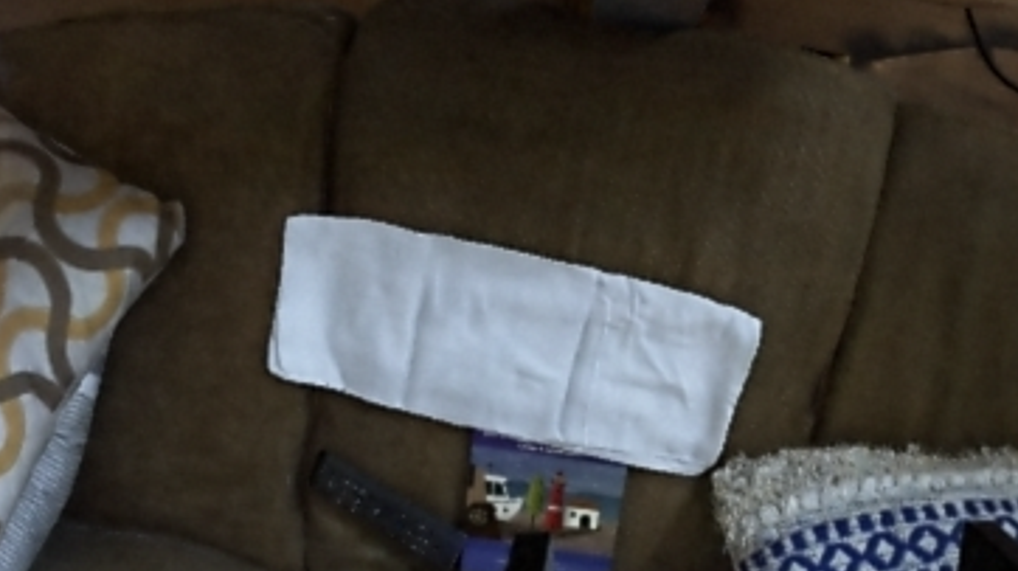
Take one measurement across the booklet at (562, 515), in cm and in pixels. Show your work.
Physical span ≈ 15.6 cm
Endpoints: (466, 500), (618, 525)
Span in the image = √((618 - 466)² + (525 - 500)²) = 154 px
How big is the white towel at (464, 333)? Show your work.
Physical span ≈ 46.7 cm
Endpoints: (278, 292), (738, 395)
Span in the image = √((738 - 278)² + (395 - 292)²) = 471 px
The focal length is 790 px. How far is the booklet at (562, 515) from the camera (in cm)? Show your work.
Depth = focal length · physical span / span in the image = 790 · 15.6 / 154 = 80.0 cm
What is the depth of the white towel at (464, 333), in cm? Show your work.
Depth = focal length · physical span / span in the image = 790 · 46.7 / 471 = 78.3 cm
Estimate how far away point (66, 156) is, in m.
0.629
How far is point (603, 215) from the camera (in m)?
0.716
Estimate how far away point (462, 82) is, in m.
0.688
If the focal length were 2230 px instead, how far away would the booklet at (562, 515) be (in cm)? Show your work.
Depth = focal length · physical span / span in the image = 2230 · 15.6 / 154 = 225.9 cm
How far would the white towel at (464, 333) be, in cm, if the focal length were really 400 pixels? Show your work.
Depth = focal length · physical span / span in the image = 400 · 46.7 / 471 = 39.7 cm
